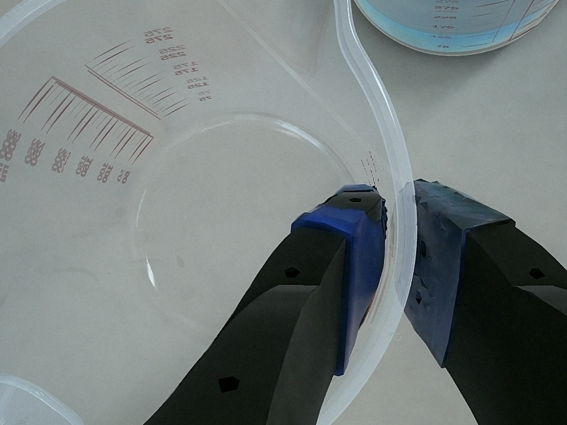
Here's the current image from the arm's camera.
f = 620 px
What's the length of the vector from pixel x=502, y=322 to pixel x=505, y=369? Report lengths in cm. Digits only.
0.7

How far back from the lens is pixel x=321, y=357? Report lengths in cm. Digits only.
9.1

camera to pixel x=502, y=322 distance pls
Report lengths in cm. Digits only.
8.4

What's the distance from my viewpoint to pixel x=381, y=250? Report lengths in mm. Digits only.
105

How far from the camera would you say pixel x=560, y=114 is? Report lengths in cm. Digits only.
20.7

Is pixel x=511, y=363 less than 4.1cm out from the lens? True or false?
false

